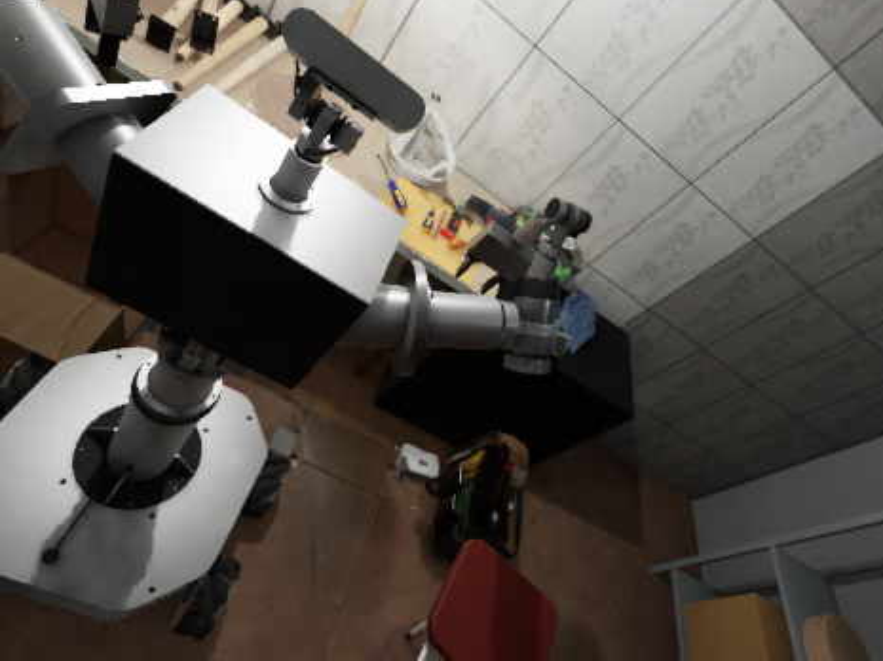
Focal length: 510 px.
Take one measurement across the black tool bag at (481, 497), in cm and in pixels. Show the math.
Real size ≈ 31.8 cm
Edges: (440, 493), (523, 502)
Size in pixels = sqrt((523 - 440)^2 + (502 - 493)^2) = 83 px
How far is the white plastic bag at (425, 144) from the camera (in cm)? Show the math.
Real size ≈ 19.7 cm
Edges: (400, 175), (444, 123)
Size in pixels = sqrt((444 - 400)^2 + (175 - 123)^2) = 68 px
Depth = focal length * real size / size in pixels = 510 * 19.7 / 68 = 147.8 cm
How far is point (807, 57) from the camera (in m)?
1.329
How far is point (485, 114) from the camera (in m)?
1.556
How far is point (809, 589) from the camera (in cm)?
202.4
